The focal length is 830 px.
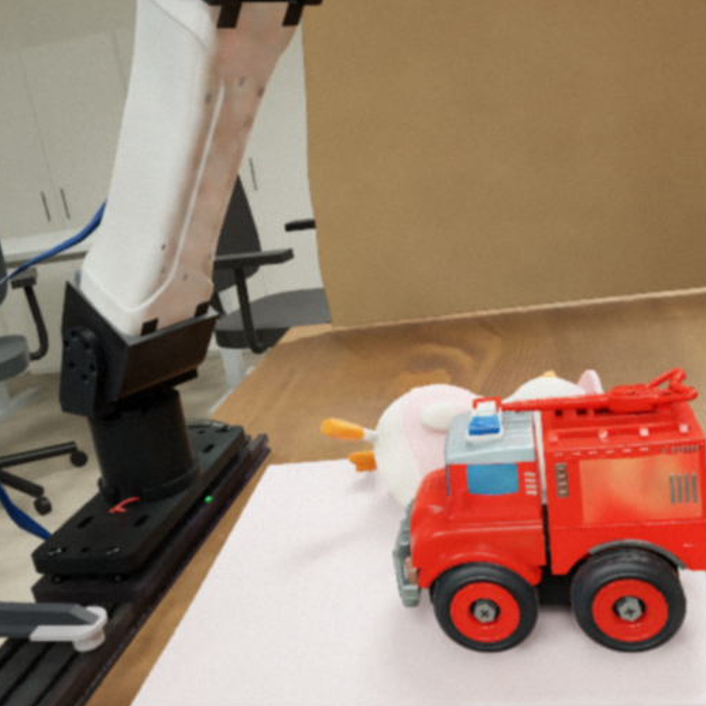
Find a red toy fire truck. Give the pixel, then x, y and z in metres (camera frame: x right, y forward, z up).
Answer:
(621, 531), at (0.080, 0.247, -0.053)

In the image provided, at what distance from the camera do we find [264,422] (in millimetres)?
777

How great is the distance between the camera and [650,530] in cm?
24.5

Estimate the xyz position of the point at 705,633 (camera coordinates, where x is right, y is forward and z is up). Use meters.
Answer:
(0.108, 0.255, -0.086)

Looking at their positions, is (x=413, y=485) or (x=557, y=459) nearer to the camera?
(x=557, y=459)

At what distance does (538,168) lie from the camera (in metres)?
0.972

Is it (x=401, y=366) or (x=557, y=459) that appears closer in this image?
(x=557, y=459)

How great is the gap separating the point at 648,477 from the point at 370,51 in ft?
2.696

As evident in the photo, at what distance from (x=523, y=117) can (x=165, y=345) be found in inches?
24.29

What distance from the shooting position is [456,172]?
989 mm

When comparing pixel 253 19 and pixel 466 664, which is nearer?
pixel 466 664

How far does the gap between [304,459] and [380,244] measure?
423 millimetres

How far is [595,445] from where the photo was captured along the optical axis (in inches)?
9.60

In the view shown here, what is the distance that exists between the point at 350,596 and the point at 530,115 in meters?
0.772

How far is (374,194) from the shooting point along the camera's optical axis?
1.013 m

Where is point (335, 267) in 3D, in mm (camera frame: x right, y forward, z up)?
(-23, 1049, 107)

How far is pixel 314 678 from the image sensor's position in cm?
26.1

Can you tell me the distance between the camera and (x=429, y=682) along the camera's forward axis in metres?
0.251
